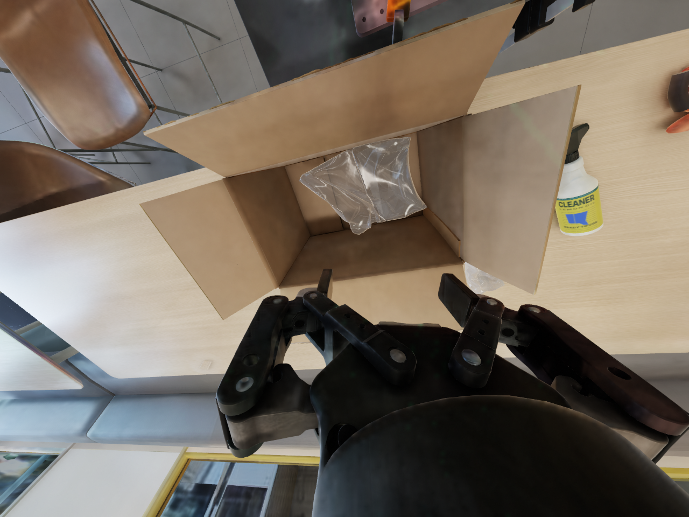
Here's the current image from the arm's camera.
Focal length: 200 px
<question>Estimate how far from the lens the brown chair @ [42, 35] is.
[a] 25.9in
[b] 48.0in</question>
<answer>[a]</answer>
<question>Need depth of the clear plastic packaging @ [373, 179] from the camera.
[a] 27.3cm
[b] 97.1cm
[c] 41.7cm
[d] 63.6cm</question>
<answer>[c]</answer>
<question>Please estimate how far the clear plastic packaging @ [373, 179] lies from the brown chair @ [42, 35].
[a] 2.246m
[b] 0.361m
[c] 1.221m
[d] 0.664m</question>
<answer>[c]</answer>
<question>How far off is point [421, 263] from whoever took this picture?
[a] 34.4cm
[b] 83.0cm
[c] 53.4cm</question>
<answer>[a]</answer>
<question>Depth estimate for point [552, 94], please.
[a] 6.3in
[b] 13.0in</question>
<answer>[a]</answer>
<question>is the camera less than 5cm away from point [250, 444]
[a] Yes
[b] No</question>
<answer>[b]</answer>
